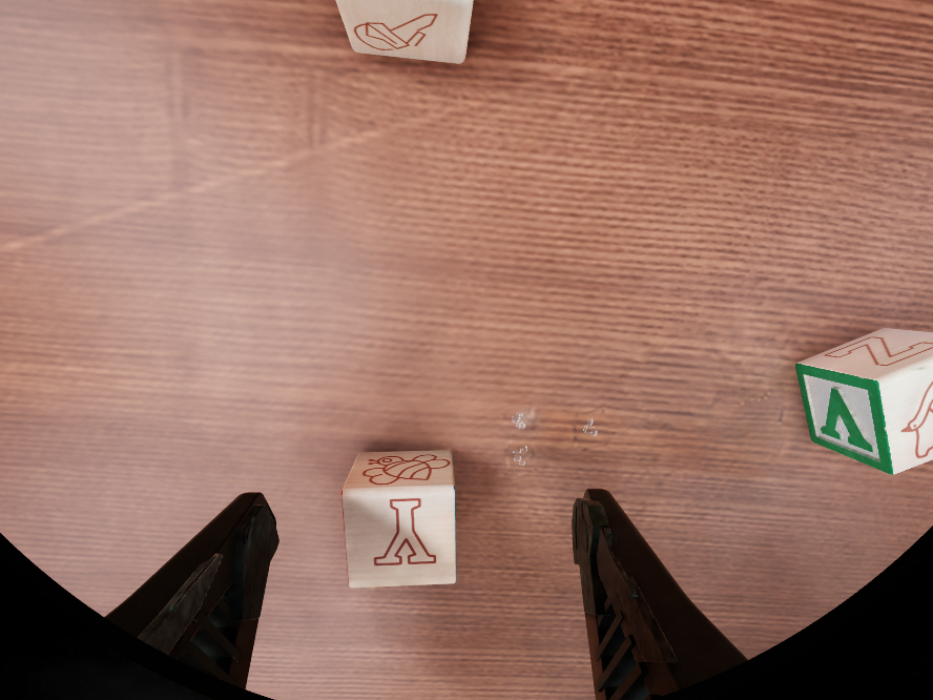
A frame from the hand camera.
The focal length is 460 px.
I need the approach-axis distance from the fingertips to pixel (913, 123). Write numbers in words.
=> ninety-two millimetres
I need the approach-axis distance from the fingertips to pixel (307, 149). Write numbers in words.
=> seventy-eight millimetres
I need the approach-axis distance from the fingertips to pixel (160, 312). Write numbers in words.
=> fifty-four millimetres
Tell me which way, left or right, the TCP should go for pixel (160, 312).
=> left
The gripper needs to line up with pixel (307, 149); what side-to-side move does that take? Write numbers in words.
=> left thirty-four millimetres
